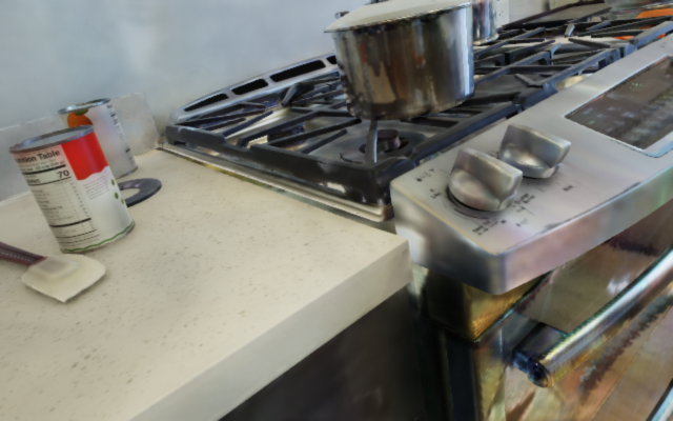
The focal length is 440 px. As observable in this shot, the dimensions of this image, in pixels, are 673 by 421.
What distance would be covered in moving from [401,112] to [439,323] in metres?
0.228

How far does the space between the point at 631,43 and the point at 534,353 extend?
52.6cm

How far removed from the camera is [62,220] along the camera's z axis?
428 mm

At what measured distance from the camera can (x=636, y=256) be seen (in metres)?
0.584

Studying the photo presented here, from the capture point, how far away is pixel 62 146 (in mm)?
406

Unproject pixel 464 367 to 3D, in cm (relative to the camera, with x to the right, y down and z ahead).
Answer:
(11.2, 13.8, 38.9)

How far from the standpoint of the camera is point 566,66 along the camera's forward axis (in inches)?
22.89

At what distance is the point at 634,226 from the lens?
55.3 centimetres

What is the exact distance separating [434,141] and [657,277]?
0.912ft

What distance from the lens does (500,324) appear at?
0.383 m

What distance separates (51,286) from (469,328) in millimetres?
355

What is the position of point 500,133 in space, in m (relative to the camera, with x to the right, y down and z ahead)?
(0.161, -0.076, 0.435)

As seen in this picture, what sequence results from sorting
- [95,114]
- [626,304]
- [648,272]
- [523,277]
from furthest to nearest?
[95,114]
[648,272]
[626,304]
[523,277]

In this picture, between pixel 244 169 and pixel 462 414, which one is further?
pixel 244 169

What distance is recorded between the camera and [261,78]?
89.2cm

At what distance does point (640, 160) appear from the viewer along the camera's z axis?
0.408 m

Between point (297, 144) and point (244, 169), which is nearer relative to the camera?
point (244, 169)
